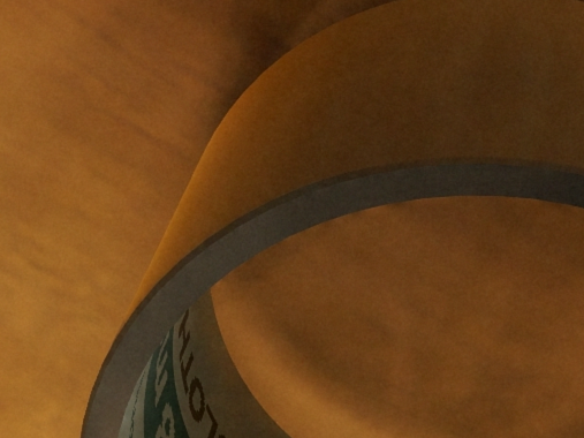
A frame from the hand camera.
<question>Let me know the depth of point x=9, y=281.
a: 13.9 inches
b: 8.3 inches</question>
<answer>b</answer>
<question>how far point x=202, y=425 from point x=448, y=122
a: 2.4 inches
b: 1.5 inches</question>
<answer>a</answer>
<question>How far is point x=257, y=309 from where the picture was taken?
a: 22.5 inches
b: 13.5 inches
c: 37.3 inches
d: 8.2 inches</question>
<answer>d</answer>
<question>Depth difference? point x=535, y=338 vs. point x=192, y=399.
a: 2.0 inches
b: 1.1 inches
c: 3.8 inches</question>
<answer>b</answer>
